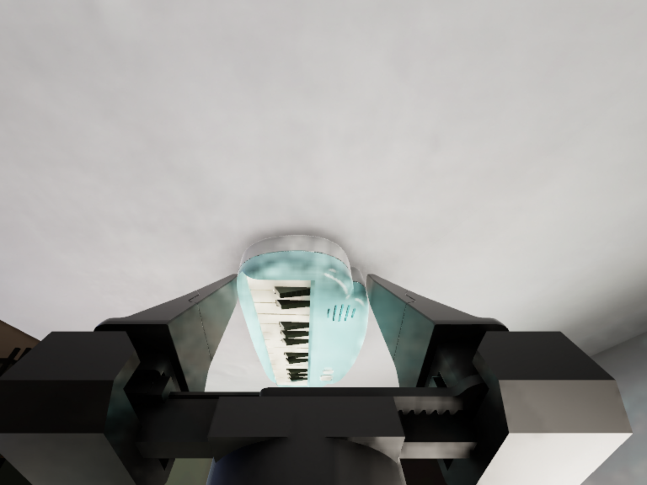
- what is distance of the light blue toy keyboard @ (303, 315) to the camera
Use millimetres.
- In this image, the depth of the light blue toy keyboard @ (303, 315) is roughly 175 millimetres.
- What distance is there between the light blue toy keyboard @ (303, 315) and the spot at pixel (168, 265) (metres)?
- The actual distance between the light blue toy keyboard @ (303, 315) and the spot at pixel (168, 265) is close to 0.095 metres.
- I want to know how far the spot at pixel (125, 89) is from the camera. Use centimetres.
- In camera coordinates, the spot at pixel (125, 89) has a depth of 8.9 centimetres.
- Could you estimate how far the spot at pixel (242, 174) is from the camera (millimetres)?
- From where the picture was taken, the spot at pixel (242, 174) is about 118 millimetres away.
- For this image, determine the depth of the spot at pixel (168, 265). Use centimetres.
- In this image, the depth of the spot at pixel (168, 265) is roughly 16.6 centimetres.
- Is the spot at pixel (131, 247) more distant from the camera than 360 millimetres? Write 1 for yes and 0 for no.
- 0
